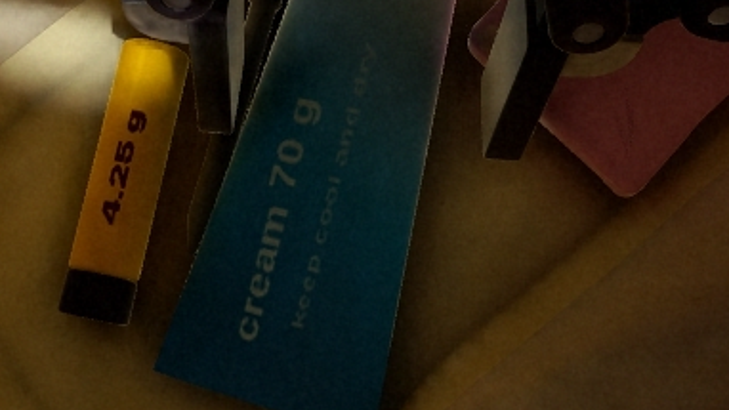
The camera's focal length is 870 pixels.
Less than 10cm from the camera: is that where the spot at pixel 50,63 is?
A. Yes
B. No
B
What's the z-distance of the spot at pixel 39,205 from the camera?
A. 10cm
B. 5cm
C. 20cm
C
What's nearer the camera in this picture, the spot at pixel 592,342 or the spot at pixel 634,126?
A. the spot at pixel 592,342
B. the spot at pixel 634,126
A
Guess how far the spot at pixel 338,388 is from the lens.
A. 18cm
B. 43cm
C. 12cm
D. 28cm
A
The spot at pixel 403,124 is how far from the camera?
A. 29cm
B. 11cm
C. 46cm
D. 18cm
D
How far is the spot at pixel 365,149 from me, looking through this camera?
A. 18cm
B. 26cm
A
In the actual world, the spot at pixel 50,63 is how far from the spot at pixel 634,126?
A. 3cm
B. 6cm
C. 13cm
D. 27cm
C
